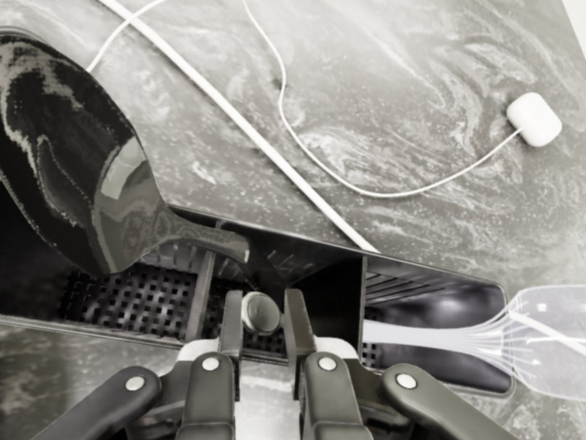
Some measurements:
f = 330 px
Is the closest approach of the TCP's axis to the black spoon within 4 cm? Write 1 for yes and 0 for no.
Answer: 0
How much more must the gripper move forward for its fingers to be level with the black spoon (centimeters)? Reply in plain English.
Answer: The forward offset of the black spoon from the gripper's fingertips along the tool axis is 0.8 cm.
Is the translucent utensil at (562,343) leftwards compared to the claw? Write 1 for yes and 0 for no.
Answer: 0
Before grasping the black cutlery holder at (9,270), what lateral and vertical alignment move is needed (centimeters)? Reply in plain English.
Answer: Lining up the fingers on the black cutlery holder at (9,270) means moving them 11.7 cm left and 0.7 cm up.
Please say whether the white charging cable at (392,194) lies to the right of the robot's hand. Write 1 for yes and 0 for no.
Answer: 1
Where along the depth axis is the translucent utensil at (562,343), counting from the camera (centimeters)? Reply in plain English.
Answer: Along the camera's viewing axis, the translucent utensil at (562,343) is 16.0 cm out.
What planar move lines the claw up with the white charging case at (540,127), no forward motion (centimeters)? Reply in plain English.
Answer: The planar move that aligns the end effector with the white charging case is 31.2 cm right and 4.9 cm up.
